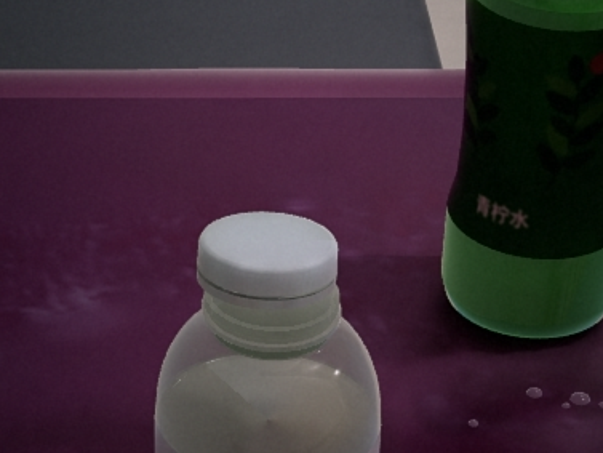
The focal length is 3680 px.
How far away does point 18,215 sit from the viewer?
1362 mm

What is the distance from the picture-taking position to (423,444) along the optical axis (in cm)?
125.5

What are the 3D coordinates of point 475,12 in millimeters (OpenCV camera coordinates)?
(59, -73, 1254)

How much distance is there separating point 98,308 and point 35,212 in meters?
0.067

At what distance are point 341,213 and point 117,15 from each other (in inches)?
28.77

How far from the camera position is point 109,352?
4.234 ft

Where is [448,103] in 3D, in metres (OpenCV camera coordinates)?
(0.058, -0.048, 1.448)

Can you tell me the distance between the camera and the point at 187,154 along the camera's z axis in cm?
140.5

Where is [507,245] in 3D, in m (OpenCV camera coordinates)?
(0.072, 0.007, 1.287)

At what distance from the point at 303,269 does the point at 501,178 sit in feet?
0.883

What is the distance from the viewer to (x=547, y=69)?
1.246m

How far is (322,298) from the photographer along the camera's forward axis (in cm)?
102.8

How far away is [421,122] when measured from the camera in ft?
4.705

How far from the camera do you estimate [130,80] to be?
1.451 metres

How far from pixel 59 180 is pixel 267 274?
378mm

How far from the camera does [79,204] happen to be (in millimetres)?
1371
